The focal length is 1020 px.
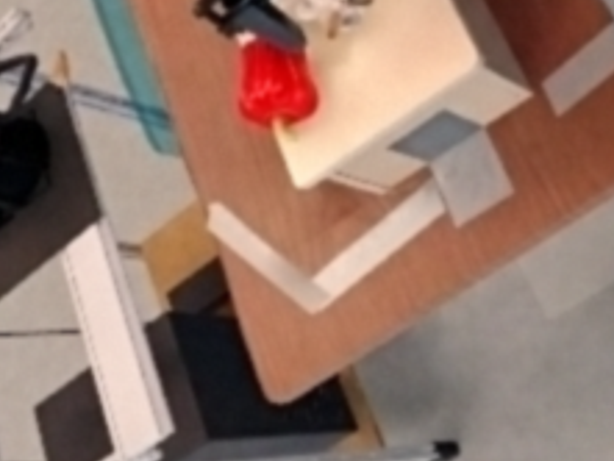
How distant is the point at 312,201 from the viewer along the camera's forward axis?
0.784m

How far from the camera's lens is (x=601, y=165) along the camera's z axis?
650 millimetres

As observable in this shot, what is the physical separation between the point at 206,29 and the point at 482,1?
0.270m

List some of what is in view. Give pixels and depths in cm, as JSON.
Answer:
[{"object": "red bell pepper", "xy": [284, 90], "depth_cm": 62.7}]

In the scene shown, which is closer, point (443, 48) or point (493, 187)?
point (443, 48)

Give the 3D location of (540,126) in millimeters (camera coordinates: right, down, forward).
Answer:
(157, -70, 678)

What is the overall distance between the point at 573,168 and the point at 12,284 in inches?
21.68

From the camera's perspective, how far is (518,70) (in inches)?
26.83

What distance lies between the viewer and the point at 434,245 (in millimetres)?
716

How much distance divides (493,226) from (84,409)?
72.2 cm

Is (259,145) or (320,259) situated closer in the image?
(320,259)

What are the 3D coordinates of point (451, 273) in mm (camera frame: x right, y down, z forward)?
(99, 29, 706)

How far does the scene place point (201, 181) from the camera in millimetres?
856

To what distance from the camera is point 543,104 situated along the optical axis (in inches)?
26.72

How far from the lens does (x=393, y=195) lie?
0.742m

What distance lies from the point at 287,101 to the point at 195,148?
9.79 inches

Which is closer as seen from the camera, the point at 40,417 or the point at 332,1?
the point at 332,1

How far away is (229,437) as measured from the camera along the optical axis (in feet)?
3.835
